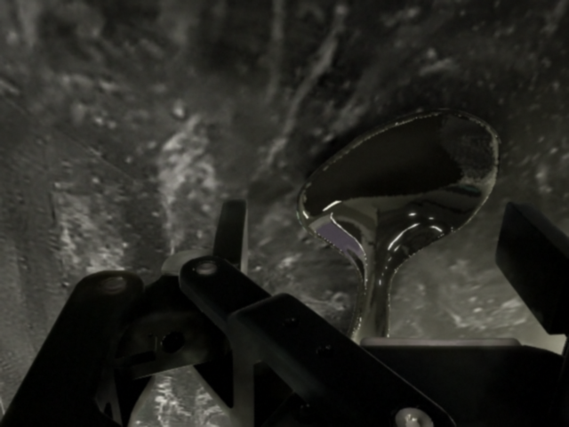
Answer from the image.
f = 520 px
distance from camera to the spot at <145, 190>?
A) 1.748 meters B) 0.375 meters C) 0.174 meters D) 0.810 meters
C) 0.174 meters
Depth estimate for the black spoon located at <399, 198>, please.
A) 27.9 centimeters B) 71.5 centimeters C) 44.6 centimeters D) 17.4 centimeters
D) 17.4 centimeters
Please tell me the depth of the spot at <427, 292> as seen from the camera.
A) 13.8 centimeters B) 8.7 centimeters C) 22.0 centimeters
C) 22.0 centimeters
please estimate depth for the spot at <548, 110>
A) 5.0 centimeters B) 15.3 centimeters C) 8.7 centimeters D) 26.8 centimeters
B) 15.3 centimeters
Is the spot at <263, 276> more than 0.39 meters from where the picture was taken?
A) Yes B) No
B) No
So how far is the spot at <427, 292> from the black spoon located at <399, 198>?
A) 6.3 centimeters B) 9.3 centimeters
A) 6.3 centimeters
